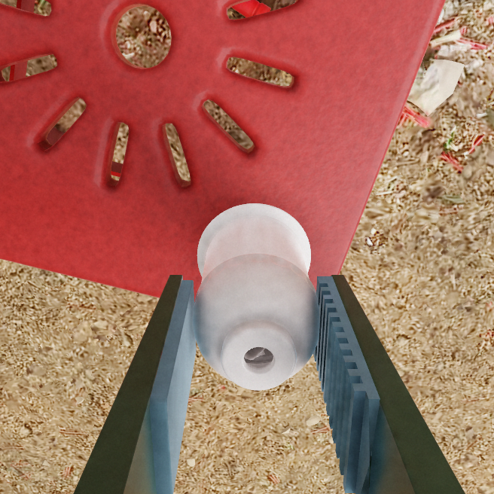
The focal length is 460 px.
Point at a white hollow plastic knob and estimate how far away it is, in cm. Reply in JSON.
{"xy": [226, 299], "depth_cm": 11.2}
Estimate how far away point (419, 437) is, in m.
0.072
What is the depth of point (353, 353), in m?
0.092
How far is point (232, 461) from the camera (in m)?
0.557
